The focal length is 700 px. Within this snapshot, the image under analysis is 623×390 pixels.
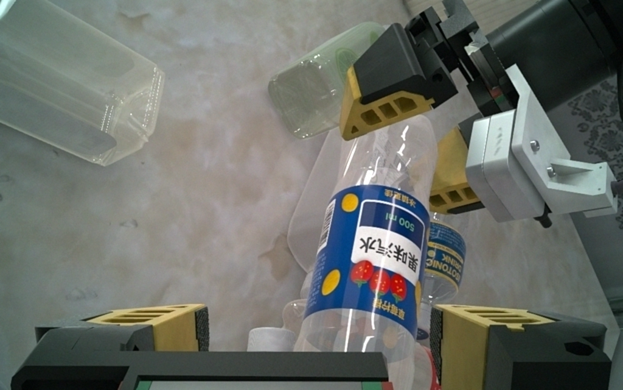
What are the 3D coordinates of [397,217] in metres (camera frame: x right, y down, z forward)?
(0.045, 0.012, 0.362)

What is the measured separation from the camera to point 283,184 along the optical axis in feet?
1.733

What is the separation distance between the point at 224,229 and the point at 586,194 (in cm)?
23.8

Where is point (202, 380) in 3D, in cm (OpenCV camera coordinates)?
(-2.0, 3.3, 12.6)

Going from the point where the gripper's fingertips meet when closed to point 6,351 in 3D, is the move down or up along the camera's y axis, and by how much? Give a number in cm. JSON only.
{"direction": "down", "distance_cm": 3.9}

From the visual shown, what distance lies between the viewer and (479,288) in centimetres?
71.0

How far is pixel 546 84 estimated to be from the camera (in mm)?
371

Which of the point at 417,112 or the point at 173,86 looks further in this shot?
the point at 173,86

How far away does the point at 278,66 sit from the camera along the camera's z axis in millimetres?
557

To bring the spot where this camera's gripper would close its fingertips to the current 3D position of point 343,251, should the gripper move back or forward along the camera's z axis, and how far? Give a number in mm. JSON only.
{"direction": "forward", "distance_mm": 134}

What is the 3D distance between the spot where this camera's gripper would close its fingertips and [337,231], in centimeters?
14.7

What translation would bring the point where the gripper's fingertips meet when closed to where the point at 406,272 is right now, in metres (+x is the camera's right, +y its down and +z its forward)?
(0.045, 0.000, 0.130)

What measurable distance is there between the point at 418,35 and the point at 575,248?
615 mm

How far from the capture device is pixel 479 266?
2.365ft

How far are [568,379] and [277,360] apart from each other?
0.059m

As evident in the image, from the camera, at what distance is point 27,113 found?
0.354 meters

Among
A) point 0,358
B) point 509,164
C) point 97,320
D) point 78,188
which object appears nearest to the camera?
point 97,320

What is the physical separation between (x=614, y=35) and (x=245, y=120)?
0.840 feet

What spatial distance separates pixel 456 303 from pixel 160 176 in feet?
1.139

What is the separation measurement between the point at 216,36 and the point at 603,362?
422mm

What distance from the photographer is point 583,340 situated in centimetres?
14.7

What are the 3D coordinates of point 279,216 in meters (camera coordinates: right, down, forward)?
(-0.024, 0.016, 0.516)

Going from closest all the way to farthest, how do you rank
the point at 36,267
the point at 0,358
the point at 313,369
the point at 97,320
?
the point at 313,369, the point at 97,320, the point at 0,358, the point at 36,267

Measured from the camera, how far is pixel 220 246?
467 millimetres

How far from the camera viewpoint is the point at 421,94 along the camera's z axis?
0.367m

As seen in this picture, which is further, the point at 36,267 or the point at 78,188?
the point at 78,188

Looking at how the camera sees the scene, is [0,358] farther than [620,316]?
No
